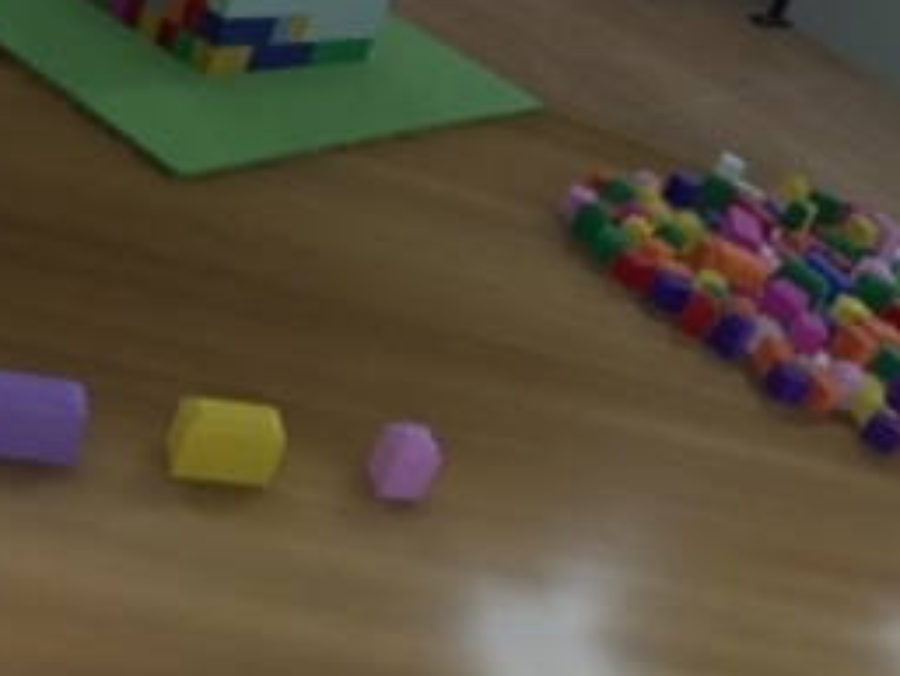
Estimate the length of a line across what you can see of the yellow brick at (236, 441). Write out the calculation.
Physical size ≈ 1.8 cm
Opposite edges: (168, 434), (283, 447)
Apparent size = √((283 − 168)² + (447 − 434)²) = 116 px
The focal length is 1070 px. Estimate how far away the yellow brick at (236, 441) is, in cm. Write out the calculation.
Depth = focal length × physical size / apparent size = 1070 × 1.8 / 116 = 16.6 cm
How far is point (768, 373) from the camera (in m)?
0.268
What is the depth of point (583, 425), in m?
0.225
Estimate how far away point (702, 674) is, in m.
0.174
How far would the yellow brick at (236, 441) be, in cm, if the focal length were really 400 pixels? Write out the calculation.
Depth = focal length × physical size / apparent size = 400 × 1.8 / 116 = 6.2 cm
